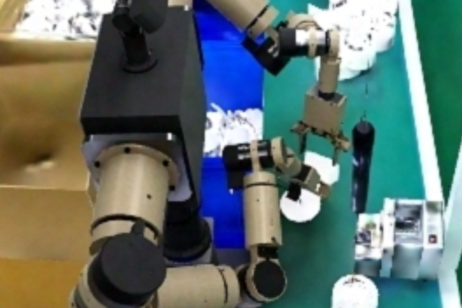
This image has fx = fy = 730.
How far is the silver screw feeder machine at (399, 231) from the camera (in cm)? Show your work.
True size ~ 17.7 cm
Opposite edges: (395, 277), (402, 199)
Apparent size = sqrt((402 - 395)**2 + (277 - 199)**2) = 78 px
Distance from the camera = focal length * true size / apparent size = 730 * 17.7 / 78 = 165.7 cm
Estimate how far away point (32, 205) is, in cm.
200.2
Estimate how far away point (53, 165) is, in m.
2.46
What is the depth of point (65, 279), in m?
2.31
